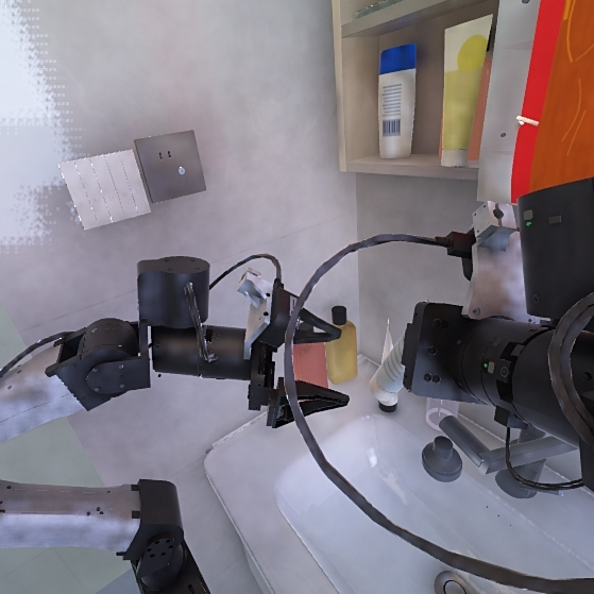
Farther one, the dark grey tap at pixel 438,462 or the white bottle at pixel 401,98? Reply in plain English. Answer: The white bottle is the more distant one.
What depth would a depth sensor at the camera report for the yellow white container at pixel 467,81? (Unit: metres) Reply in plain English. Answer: It's roughly 0.406 m from the lens.
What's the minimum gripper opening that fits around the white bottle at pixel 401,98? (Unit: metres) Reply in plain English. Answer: Approximately 0.054 m.
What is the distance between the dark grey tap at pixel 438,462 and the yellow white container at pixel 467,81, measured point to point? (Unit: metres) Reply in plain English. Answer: ~0.454 m
